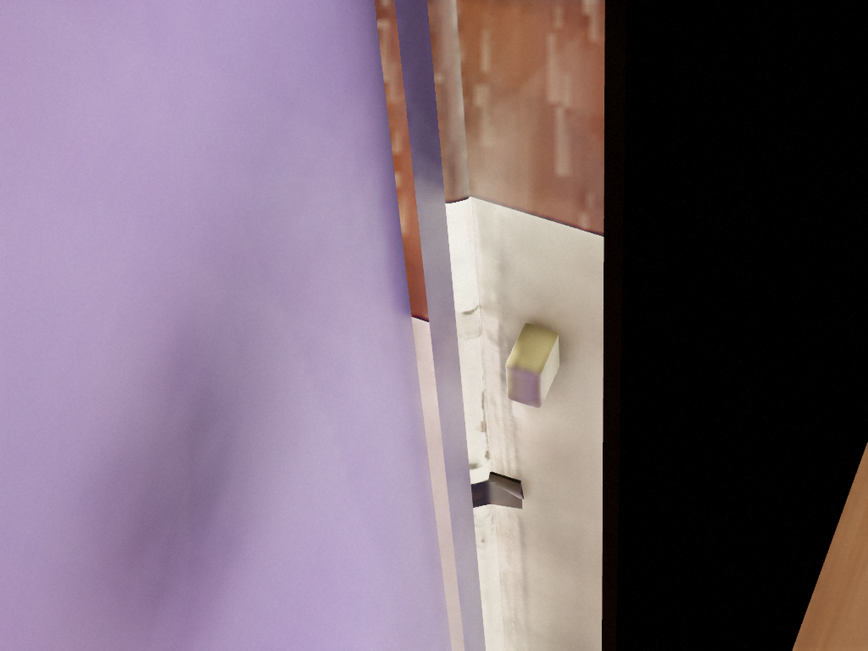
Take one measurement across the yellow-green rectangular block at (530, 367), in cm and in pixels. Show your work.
True size ≈ 2.7 cm
Opposite edges: (516, 401), (548, 329)
Size in the image = √((548 - 516)² + (401 - 329)²) = 79 px
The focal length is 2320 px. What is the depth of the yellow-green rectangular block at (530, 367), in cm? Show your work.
Depth = focal length · true size / size in the image = 2320 · 2.7 / 79 = 79.3 cm
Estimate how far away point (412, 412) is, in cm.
72.0
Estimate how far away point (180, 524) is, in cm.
55.0
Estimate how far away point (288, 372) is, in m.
0.59
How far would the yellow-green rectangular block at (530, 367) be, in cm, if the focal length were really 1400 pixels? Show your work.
Depth = focal length · true size / size in the image = 1400 · 2.7 / 79 = 47.8 cm
